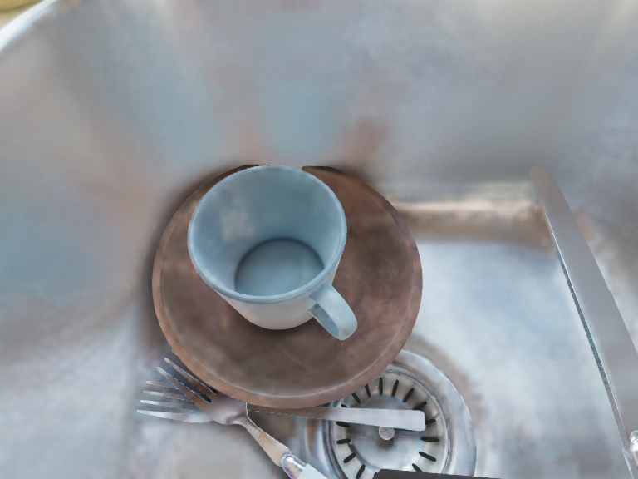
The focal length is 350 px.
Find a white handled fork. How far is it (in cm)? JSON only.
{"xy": [230, 412], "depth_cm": 23.4}
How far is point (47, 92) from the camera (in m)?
0.170
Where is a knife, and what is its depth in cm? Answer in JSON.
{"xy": [592, 283], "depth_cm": 14.9}
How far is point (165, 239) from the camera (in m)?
0.259
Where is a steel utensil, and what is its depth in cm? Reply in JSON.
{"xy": [374, 417], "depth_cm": 24.7}
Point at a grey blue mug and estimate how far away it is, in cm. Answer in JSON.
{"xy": [267, 262], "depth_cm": 28.0}
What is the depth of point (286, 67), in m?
0.223
